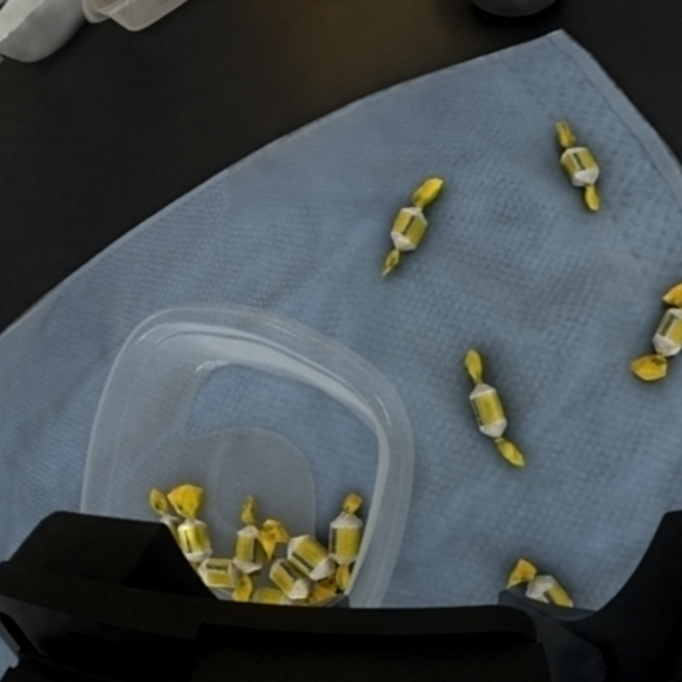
The distance between the lens and the sweet at pixel (301,549) is twenty-three centimetres.
The straight-line distance between the white bowl at pixel (43,31) and the sweet at pixel (301,549) is sixty centimetres.
The camera sees the spot at pixel (286,388) at a depth of twenty-seven centimetres.
In this image, the depth of the spot at pixel (538,211) is roughly twenty-four centimetres.
